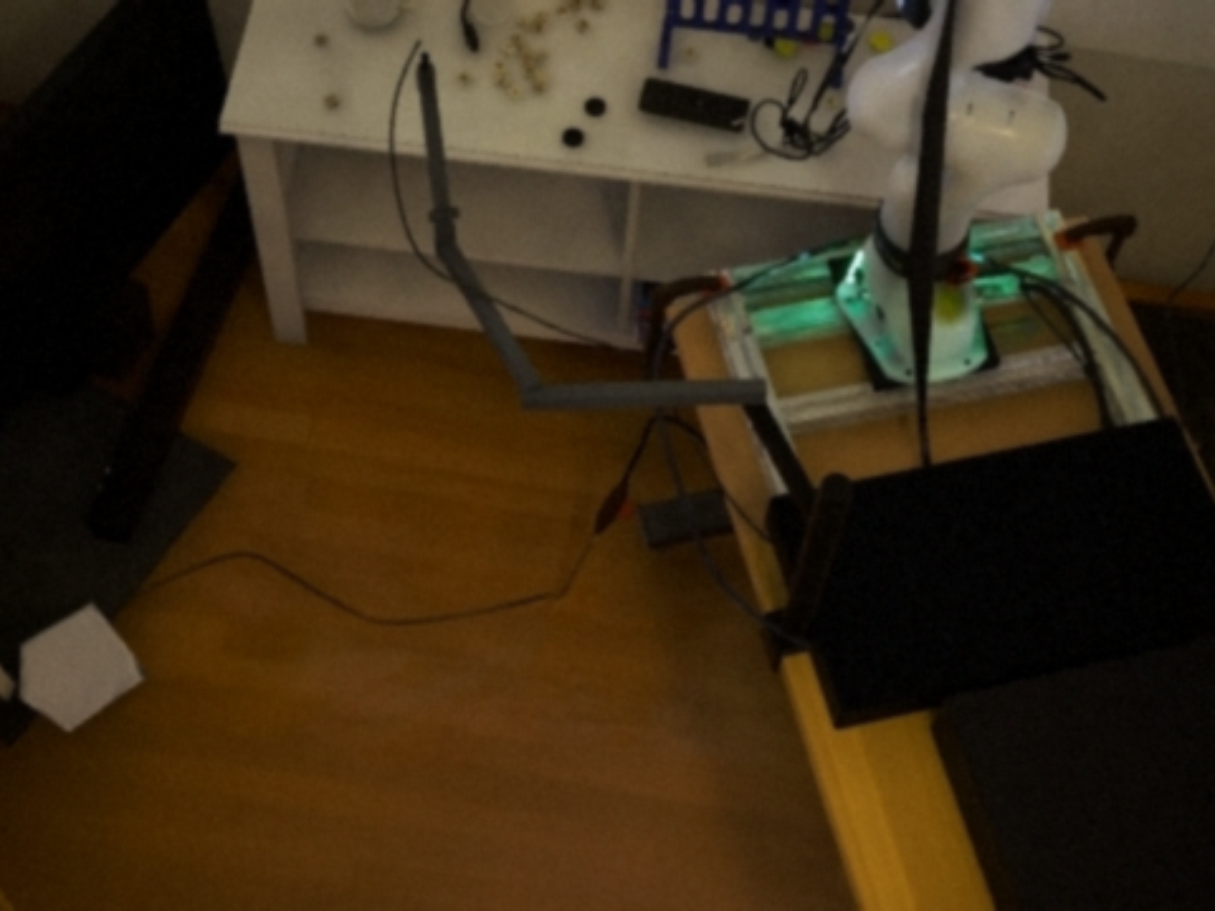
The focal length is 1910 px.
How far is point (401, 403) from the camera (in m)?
3.295
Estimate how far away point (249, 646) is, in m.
3.055
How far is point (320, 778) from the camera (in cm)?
295.1
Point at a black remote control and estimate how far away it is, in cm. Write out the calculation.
Position in the image: (694, 105)
Edges: (640, 93), (746, 117)
Apparent size = sqrt((746 - 640)**2 + (117 - 93)**2) = 109 px
True size ~ 16.1 cm
Distance = focal length * true size / apparent size = 1910 * 16.1 / 109 = 282.1 cm
